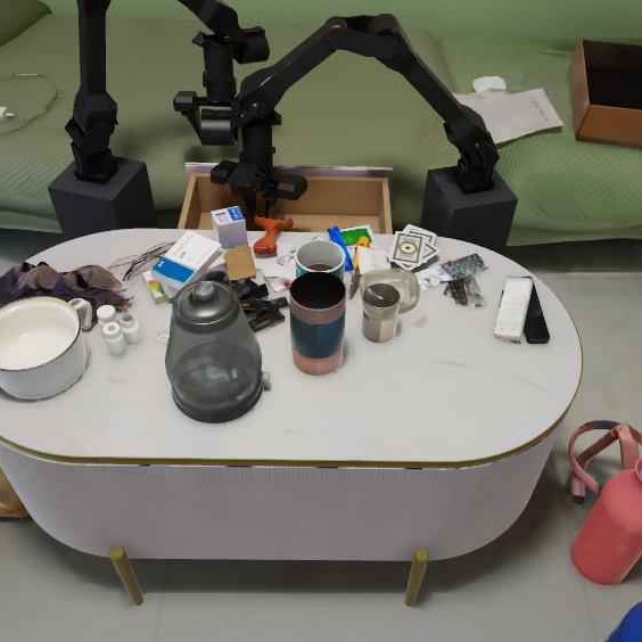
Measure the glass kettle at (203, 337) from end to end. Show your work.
Physical span ≈ 20.7 cm
Endpoints: (185, 285), (233, 419)
Span in pixels = √((233 - 185)² + (419 - 285)²) = 142 px
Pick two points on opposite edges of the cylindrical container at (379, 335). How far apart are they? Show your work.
Physical span ≈ 5.4 cm
Endpoints: (362, 326), (395, 328)
Span in pixels = √((395 - 362)² + (328 - 326)²) = 33 px
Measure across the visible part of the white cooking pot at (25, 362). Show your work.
Physical span ≈ 15.6 cm
Endpoints: (32, 297), (32, 398)
Span in pixels = 398 - 297 = 101 px
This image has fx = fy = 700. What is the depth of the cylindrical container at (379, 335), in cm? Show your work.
Depth = focal length × physical span / span in pixels = 700 × 5.4 / 33 = 114.5 cm
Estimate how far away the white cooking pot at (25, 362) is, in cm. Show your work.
Depth = focal length × physical span / span in pixels = 700 × 15.6 / 101 = 108.1 cm
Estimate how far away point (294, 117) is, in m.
1.722
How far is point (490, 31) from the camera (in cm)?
207.5
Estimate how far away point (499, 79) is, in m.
1.838
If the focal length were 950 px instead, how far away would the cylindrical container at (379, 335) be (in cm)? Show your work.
Depth = focal length × physical span / span in pixels = 950 × 5.4 / 33 = 155.5 cm
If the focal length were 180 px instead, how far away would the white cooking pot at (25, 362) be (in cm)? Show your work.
Depth = focal length × physical span / span in pixels = 180 × 15.6 / 101 = 27.8 cm
